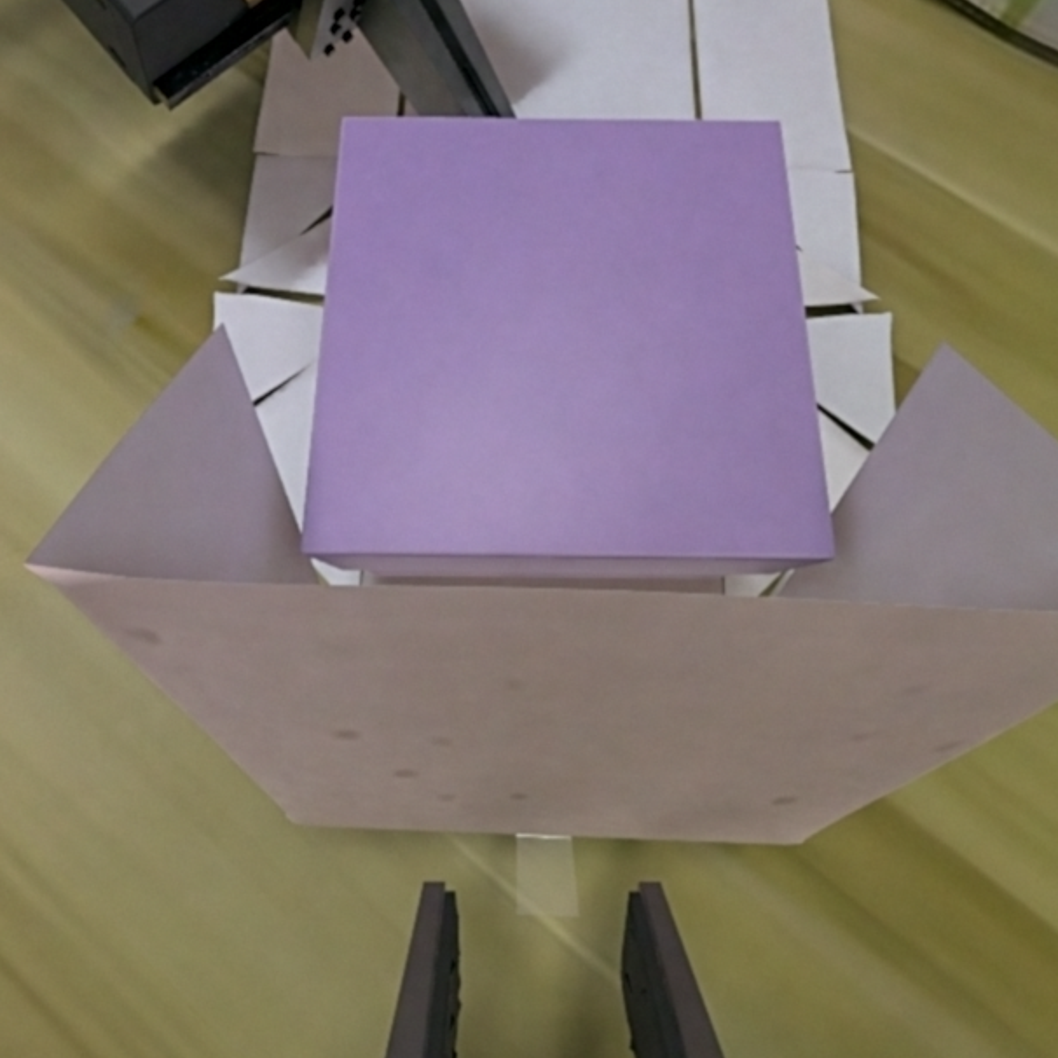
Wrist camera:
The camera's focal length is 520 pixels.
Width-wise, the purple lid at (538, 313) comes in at 12 cm.
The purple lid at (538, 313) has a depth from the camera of 13 cm.
